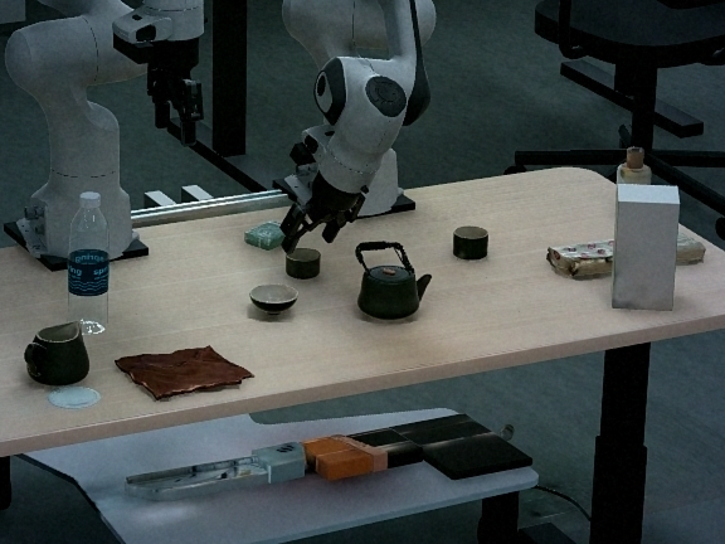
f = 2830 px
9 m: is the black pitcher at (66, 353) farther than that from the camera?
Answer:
no
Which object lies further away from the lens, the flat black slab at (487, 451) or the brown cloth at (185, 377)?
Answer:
flat black slab
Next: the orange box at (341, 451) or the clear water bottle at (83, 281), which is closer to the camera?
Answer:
clear water bottle
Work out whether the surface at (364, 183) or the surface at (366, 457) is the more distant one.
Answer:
surface at (366, 457)
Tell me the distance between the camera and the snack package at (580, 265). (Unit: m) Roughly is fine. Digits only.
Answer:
4.5
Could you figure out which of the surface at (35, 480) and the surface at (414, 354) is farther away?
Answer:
surface at (35, 480)
